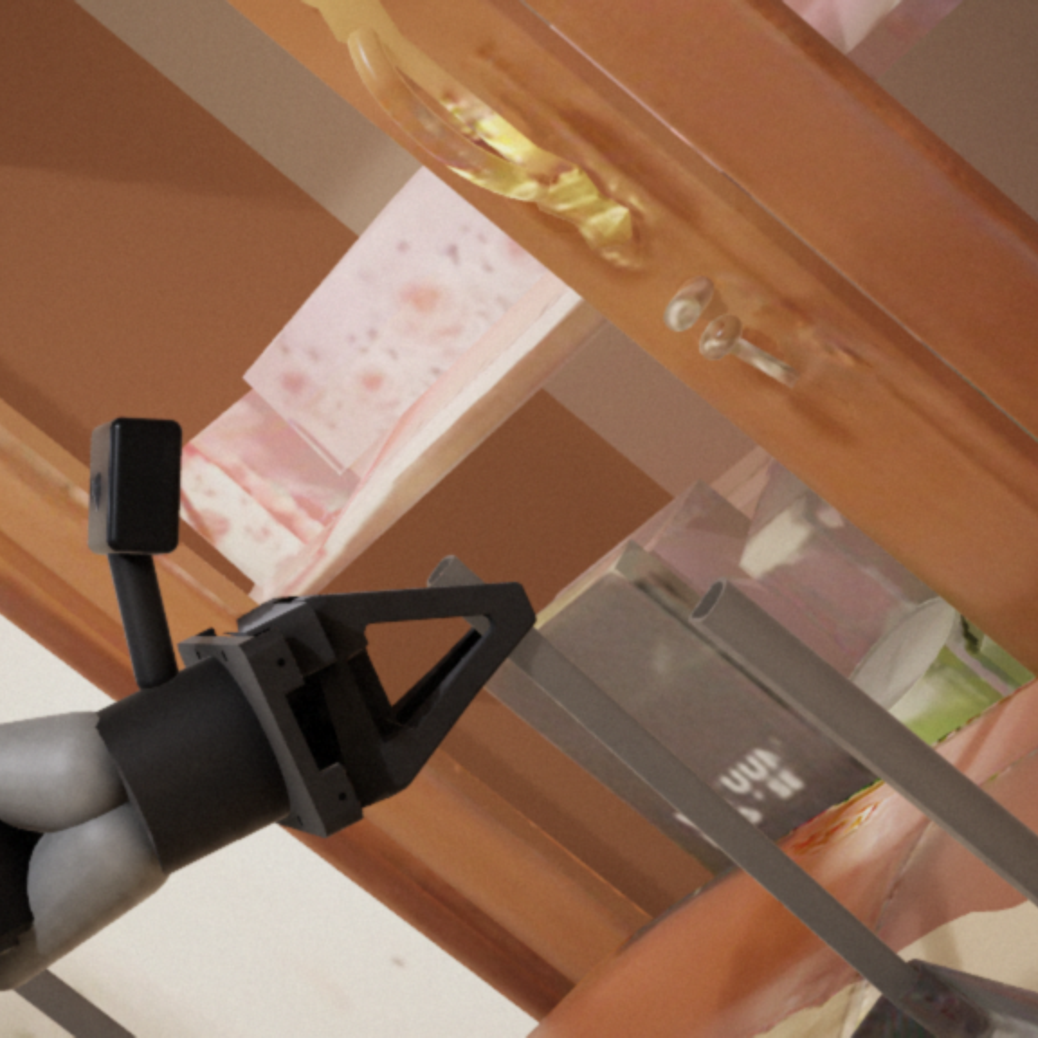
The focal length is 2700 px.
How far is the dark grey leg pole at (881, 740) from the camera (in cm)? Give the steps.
Actual size ≈ 1.4 cm
Edges: (862, 763), (899, 719)
Size in pixels = √((899 − 862)² + (763 − 719)²) = 57 px
Distance = focal length × actual size ÷ size in pixels = 2700 × 1.4 ÷ 57 = 66.3 cm
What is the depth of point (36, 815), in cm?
83.8
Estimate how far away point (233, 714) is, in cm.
83.6
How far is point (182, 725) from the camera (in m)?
0.83
